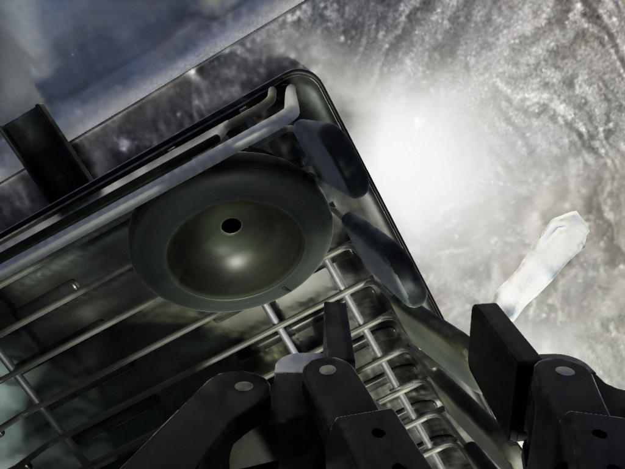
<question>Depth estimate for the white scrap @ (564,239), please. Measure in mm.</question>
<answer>355 millimeters.</answer>
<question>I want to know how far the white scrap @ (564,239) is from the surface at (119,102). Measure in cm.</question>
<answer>35.9 centimeters.</answer>
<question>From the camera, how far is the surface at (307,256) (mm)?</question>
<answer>252 millimeters.</answer>
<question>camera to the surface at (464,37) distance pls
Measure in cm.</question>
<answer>32.6 centimeters.</answer>
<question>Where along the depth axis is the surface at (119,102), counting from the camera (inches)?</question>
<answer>18.3 inches.</answer>
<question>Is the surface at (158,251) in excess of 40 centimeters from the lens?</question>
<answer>No.</answer>
